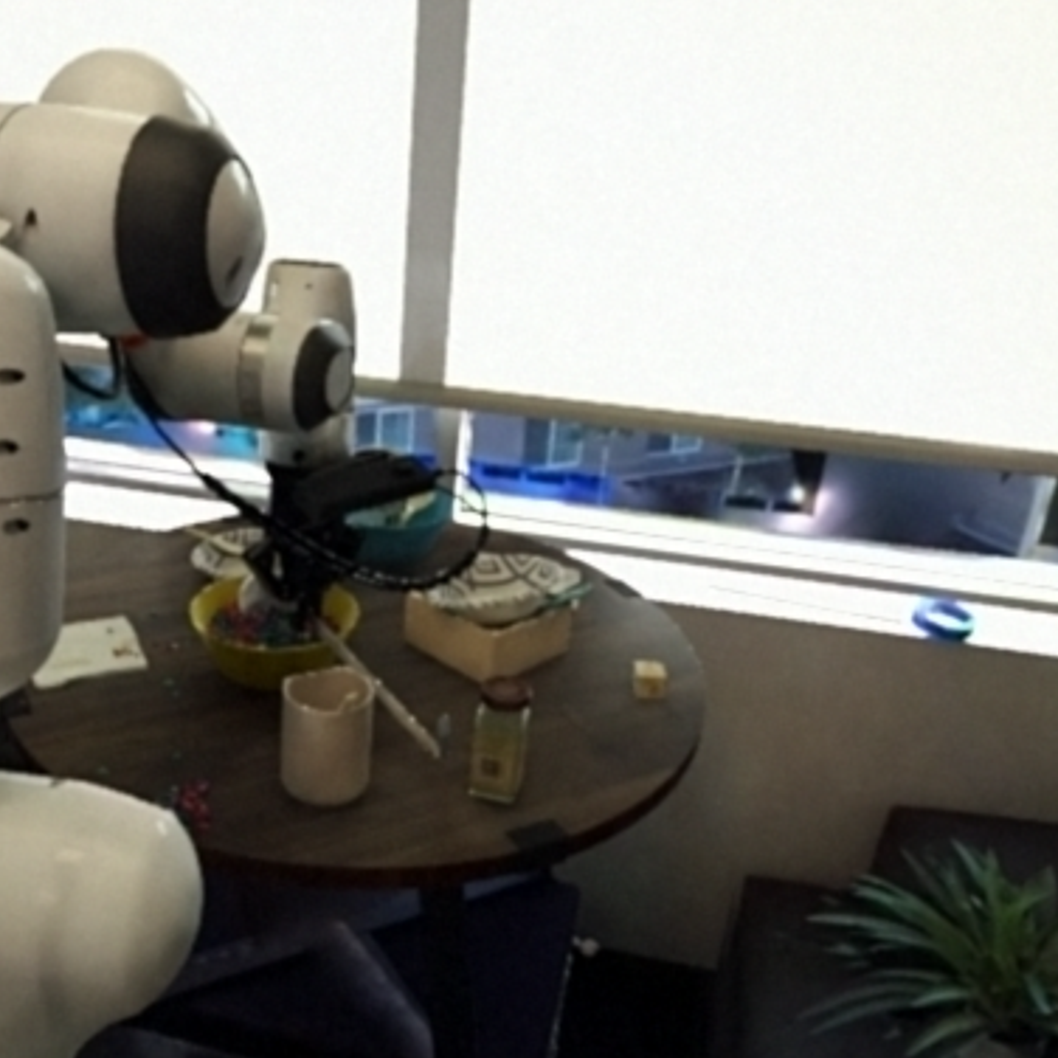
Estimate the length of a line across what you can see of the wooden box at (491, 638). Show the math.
Actual size ~ 18.3 cm
Edges: (405, 632), (568, 644)
Apparent size = sqrt((568 - 405)**2 + (644 - 632)**2) = 163 px
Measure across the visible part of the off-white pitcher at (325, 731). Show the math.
Actual size ~ 12.3 cm
Edges: (322, 806), (329, 669)
Apparent size = sqrt((329 - 322)**2 + (806 - 669)**2) = 137 px
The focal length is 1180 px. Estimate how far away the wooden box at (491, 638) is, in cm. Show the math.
Depth = focal length * actual size / apparent size = 1180 * 18.3 / 163 = 132.5 cm
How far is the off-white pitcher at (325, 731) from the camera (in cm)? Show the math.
Depth = focal length * actual size / apparent size = 1180 * 12.3 / 137 = 105.9 cm
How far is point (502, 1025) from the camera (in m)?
1.369
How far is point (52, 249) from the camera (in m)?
0.533
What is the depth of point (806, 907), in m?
1.974
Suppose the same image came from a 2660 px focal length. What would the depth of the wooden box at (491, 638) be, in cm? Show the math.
Depth = focal length * actual size / apparent size = 2660 * 18.3 / 163 = 298.6 cm
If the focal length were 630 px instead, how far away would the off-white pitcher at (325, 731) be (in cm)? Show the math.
Depth = focal length * actual size / apparent size = 630 * 12.3 / 137 = 56.6 cm
